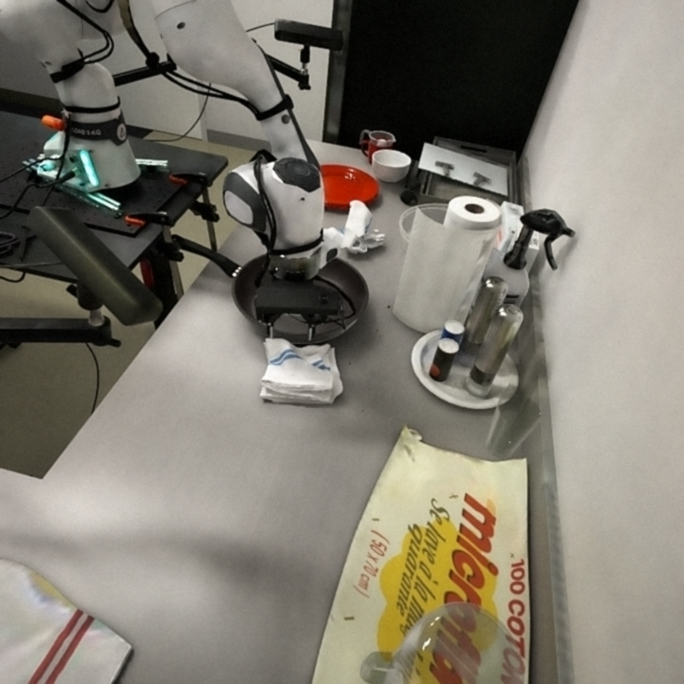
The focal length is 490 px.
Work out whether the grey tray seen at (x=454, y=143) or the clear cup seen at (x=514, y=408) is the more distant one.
It's the grey tray.
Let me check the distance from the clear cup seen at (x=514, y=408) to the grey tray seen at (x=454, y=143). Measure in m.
Looks like 1.210 m.
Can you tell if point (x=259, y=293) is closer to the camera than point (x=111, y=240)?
Yep
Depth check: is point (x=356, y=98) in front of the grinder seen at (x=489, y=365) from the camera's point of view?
Nope
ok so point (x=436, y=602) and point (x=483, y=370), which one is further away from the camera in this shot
Farther: point (x=483, y=370)
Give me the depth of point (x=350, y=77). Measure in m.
The camera is 1.734 m from point (x=350, y=77).
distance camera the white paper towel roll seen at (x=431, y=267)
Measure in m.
The white paper towel roll seen at (x=431, y=267) sits about 1.022 m away.
